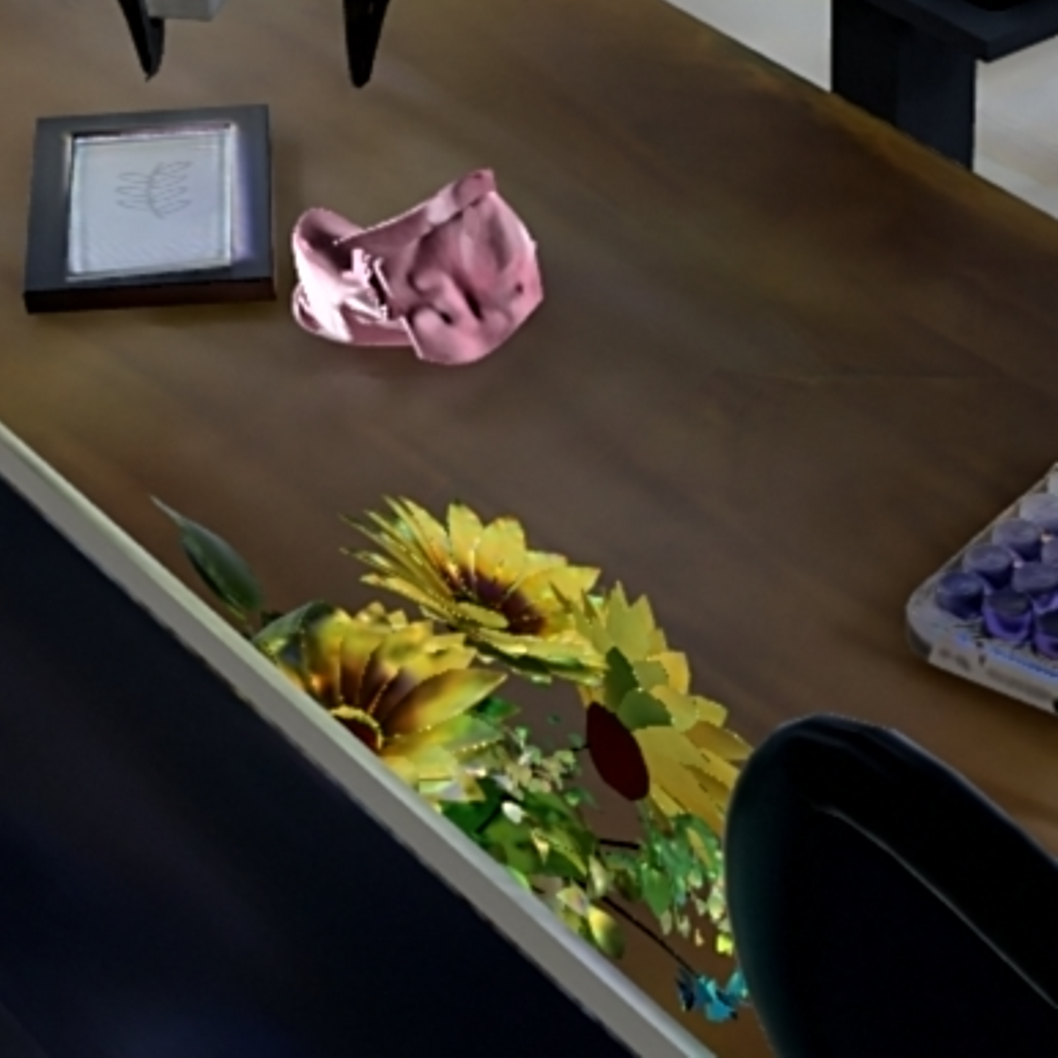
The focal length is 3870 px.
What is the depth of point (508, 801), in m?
1.213
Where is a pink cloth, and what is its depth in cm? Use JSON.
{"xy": [442, 253], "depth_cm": 161.2}
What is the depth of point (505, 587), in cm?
126.5
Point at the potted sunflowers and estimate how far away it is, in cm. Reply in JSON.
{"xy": [357, 659], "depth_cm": 120.2}
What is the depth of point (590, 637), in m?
1.238
